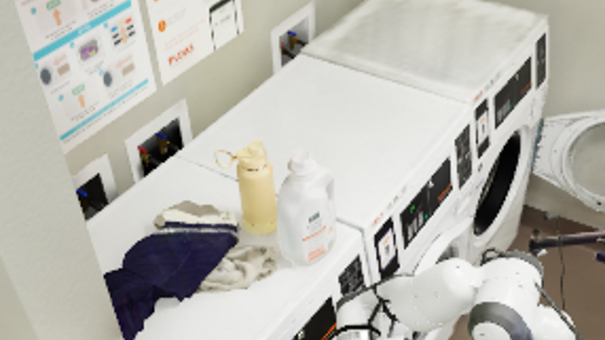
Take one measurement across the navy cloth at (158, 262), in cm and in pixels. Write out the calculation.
Physical span ≈ 18.8 cm
Opposite edges: (136, 242), (194, 295)
Apparent span = sqrt((194 - 136)^2 + (295 - 242)^2) = 79 px
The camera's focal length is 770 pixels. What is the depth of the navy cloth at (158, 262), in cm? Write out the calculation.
Distance = focal length * physical span / apparent span = 770 * 18.8 / 79 = 183.2 cm
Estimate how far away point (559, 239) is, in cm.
189.8
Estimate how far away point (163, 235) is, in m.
1.801
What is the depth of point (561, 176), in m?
3.247
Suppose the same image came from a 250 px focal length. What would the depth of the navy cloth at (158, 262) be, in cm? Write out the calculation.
Distance = focal length * physical span / apparent span = 250 * 18.8 / 79 = 59.5 cm
